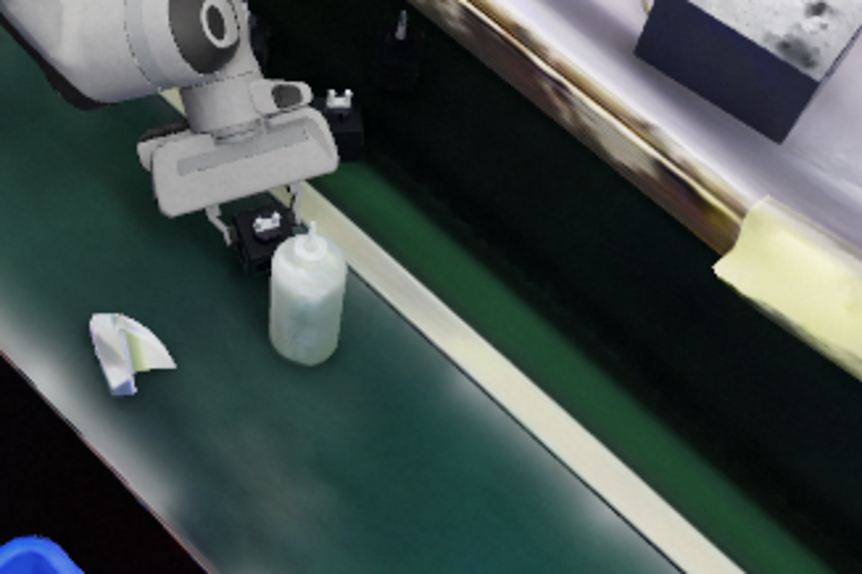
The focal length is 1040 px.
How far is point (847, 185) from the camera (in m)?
0.83
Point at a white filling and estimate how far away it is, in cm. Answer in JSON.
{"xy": [802, 22], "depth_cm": 80.6}
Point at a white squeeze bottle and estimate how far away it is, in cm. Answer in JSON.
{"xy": [299, 296], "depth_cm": 102.5}
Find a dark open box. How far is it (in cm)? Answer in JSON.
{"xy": [773, 111], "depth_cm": 81.5}
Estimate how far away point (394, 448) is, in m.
1.12
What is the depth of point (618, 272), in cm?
126.4
